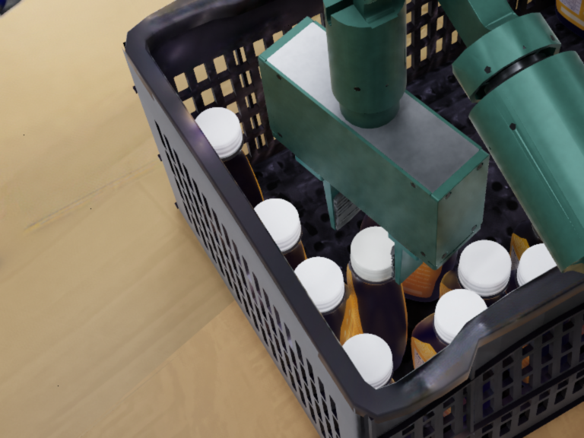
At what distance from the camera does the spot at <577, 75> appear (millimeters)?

562 mm

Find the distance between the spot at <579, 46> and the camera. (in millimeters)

1149 mm

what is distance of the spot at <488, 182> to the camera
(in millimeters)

1082 mm

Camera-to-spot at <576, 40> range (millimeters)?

1152 mm

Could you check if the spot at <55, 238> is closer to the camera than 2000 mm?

yes

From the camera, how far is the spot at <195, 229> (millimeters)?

1061 mm

